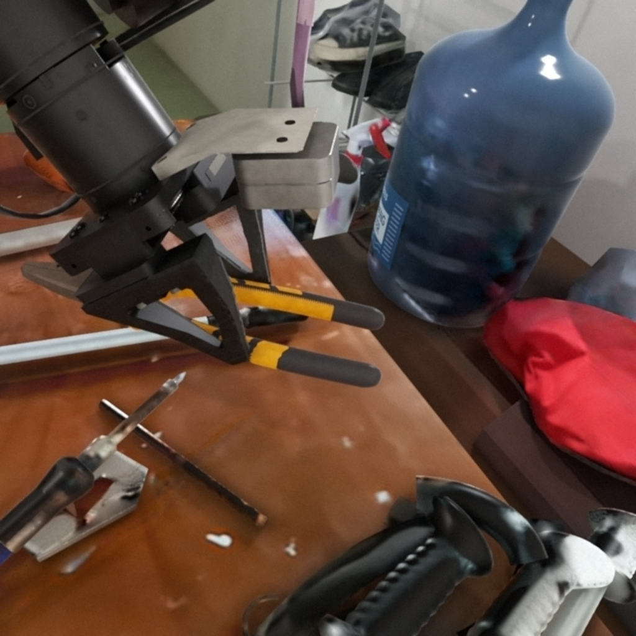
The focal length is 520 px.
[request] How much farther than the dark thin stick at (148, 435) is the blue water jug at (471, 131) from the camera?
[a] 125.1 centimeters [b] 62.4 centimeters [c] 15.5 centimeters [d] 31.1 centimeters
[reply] d
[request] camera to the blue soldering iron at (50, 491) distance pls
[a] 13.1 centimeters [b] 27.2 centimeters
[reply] b
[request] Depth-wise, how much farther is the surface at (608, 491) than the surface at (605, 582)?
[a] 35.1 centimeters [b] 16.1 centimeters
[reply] a
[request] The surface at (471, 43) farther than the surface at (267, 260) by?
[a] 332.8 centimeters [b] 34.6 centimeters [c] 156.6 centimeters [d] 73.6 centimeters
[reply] b
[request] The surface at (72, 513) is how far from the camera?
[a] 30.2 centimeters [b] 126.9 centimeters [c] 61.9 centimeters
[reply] a
